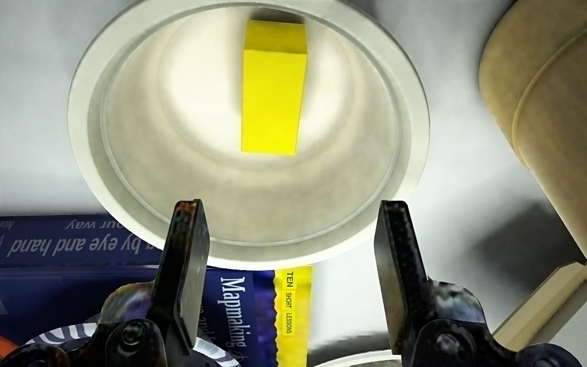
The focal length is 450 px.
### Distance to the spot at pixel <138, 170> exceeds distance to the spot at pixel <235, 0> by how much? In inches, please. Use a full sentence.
The range offset of the spot at pixel <138, 170> beyond the spot at pixel <235, 0> is 3 inches.

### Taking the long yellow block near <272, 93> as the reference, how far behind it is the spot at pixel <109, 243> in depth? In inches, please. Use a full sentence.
From the viewpoint, the spot at pixel <109, 243> is farther than the long yellow block near <272, 93> by approximately 3 inches.

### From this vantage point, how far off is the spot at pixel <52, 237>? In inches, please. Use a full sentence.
The distance from the camera to the spot at pixel <52, 237> is 11 inches.

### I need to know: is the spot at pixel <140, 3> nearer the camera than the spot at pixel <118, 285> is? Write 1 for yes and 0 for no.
1

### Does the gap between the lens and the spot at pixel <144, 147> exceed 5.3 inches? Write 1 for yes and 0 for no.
1

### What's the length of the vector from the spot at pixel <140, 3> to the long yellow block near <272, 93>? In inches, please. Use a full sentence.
The estimated distance from the long yellow block near <272, 93> to the spot at pixel <140, 3> is 3 inches.

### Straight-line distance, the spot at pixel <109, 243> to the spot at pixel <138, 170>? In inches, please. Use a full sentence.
The estimated distance from the spot at pixel <138, 170> to the spot at pixel <109, 243> is 3 inches.

